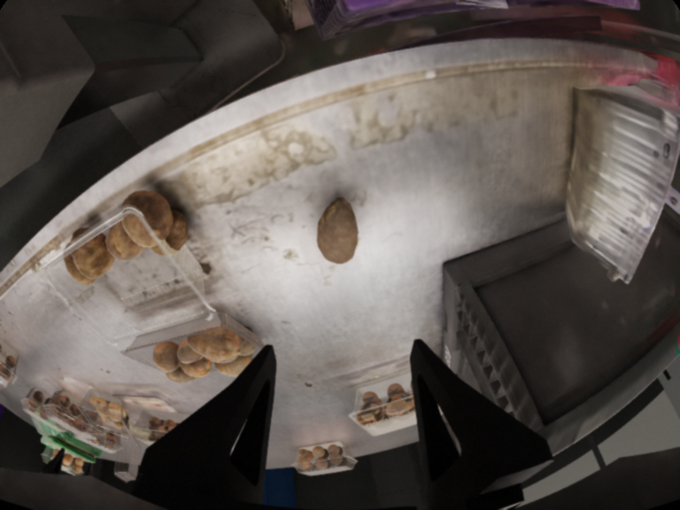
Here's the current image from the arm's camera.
how far do I still have to push forward to be even with the brown root vegetable at (337, 227)
Use cm. Roughly is fine. Leave out the unit.
Answer: 11
How distant is the surface at (394, 154) from the gripper fingertips (cm)? Roughly is fine. Leave out the unit.
Answer: 17
The surface at (561, 309) — left of the gripper or not? Answer yes or no.
Answer: No
